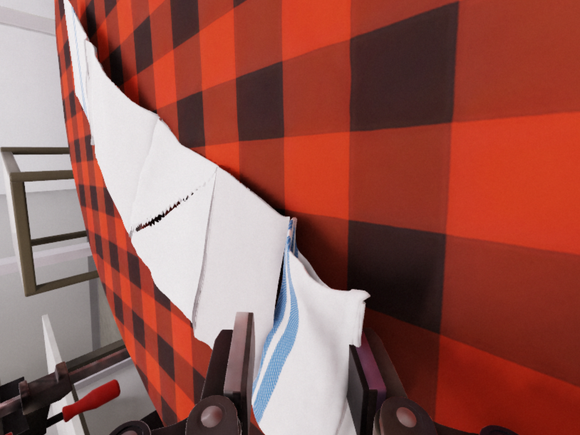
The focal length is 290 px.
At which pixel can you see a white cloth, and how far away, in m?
(308,329), 0.147 m

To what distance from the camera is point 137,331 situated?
1.249 ft

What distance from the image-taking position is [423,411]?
8.0 cm

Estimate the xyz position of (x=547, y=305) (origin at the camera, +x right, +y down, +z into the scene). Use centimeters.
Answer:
(7.9, 2.6, 9.7)

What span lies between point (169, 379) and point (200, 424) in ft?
0.991

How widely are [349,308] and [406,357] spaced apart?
0.179ft

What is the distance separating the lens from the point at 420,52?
0.107m

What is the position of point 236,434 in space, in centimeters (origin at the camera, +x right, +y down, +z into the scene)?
(-1.3, 5.1, 7.2)

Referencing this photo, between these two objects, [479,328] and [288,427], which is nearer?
[479,328]

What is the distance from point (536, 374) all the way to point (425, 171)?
74 millimetres

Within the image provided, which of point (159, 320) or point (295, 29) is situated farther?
point (159, 320)

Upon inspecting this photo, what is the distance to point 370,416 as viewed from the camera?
0.290ft

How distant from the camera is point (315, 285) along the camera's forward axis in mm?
115

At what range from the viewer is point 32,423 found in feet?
1.227

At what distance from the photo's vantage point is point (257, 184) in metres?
0.178

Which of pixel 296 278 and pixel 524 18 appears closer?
pixel 524 18

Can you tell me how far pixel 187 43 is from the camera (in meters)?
0.206
